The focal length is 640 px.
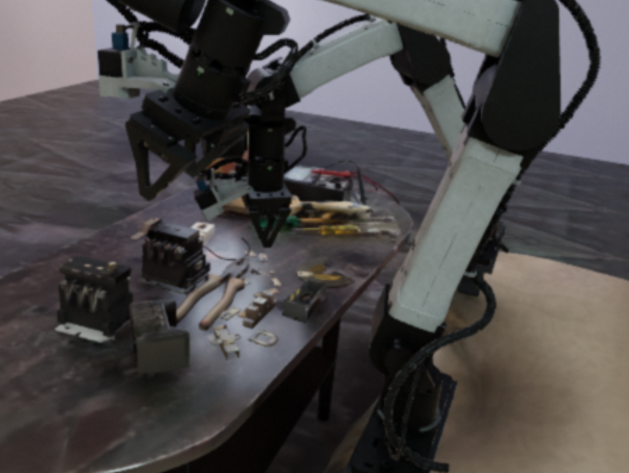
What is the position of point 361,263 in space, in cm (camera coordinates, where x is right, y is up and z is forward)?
(7.9, -4.6, 109.1)

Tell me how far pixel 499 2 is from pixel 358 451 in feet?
1.472

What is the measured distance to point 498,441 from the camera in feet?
2.985

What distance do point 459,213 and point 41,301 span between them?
2.039 feet

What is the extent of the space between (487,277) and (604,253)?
140.6 cm

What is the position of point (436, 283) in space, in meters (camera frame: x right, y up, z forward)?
(0.118, -0.045, 0.621)

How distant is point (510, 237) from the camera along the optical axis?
8.445 ft

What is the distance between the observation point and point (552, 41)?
503 millimetres

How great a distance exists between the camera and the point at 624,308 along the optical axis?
1.224 m

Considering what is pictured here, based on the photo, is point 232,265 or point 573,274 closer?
point 232,265

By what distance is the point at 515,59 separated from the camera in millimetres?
512

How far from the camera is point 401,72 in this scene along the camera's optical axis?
1.042m

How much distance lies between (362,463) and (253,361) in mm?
219

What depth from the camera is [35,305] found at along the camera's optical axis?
35.47 inches

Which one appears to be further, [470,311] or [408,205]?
[408,205]

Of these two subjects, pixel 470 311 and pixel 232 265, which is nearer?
pixel 232 265

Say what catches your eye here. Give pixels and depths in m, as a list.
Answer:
- contactor housing [158,343]: 0.749 m
- pliers [236,284]: 0.968 m
- black contactor [182,273]: 0.959 m

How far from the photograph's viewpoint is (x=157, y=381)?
767mm
